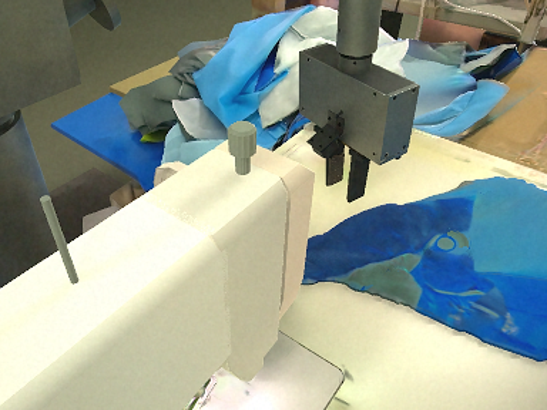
distance from camera to the point at (128, 140)?

Its depth is about 1241mm.

Camera-to-point at (40, 258) range?

Its depth is about 757mm.

does the camera sit more than 2000mm from the light blue fabric seen at (456, 117)
Answer yes or no.

No

Is the point at (257, 244) nearer the camera than the point at (479, 54) is? Answer yes or no.

Yes

Guess how far the point at (140, 383) is from the lens.

Around 253mm.

What is the distance between the camera and the point at (445, 94)?

I'd say 1064mm.

